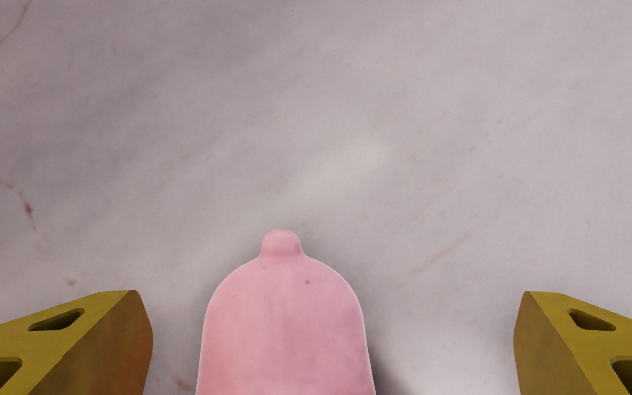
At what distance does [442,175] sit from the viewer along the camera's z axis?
5.69 inches

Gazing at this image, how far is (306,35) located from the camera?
17.2 cm

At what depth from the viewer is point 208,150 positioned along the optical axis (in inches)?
6.09

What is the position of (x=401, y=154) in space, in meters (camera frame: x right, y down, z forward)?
(0.021, -0.011, 0.149)

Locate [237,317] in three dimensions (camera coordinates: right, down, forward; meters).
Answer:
(-0.013, 0.020, 0.102)

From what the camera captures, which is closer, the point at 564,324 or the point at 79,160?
the point at 564,324

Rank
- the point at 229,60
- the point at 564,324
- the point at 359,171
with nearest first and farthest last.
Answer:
1. the point at 564,324
2. the point at 359,171
3. the point at 229,60

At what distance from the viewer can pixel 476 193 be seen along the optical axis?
141 mm

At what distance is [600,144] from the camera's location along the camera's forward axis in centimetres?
14.5

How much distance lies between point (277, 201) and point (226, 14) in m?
0.066

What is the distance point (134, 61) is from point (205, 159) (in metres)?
0.041

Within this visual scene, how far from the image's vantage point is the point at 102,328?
0.299 feet

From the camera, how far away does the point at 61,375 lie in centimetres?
8.1

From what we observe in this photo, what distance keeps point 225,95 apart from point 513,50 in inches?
3.16

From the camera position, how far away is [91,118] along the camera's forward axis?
163mm

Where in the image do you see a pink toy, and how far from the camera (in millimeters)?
[295, 361], 97 millimeters

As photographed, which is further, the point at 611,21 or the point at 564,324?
the point at 611,21
